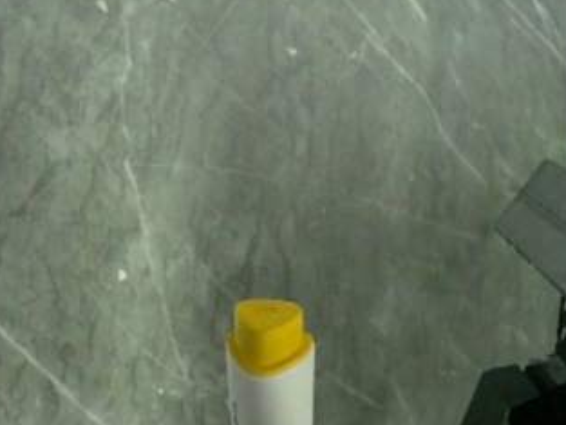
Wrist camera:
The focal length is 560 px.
Compare the depth of the surface at 472,42 and the surface at 190,422; which is closer to the camera?
The surface at 190,422, by the look of it.
what's the gap in depth from the surface at 6,306 to the surface at 315,49
Give it in cm.
The gap is 8.0 cm.
what is distance of the surface at 418,252 to the camera
Give it in cm.
27.5 cm from the camera.
What's the camera's distance to the surface at 283,163? Give it in cm.
About 25.2 cm.
In this photo, does the surface at 158,270 lie less than 40 cm from the point the shot was taken from? (yes/no)
yes
